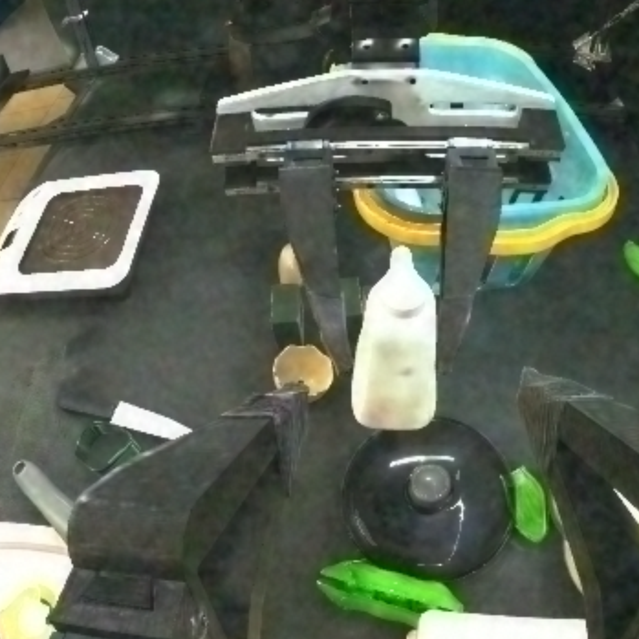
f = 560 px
1. Fingertip proximity: the green toy pea pod @ column 352, row 575 or the toy paring knife @ column 121, row 416?
The green toy pea pod.
2. Can you tell how far the green ring @ column 116, row 460 is from the camera? Measure in inches.
14.4 inches.
3. The green ring @ column 116, row 460: lateral and vertical shift needed to align the TCP? Measure in inches.
Left by 7.6 inches and down by 7.0 inches.
4. How far should you strafe to line up with the spot at pixel column 550, row 348? Measure in inches.
Right by 5.3 inches.
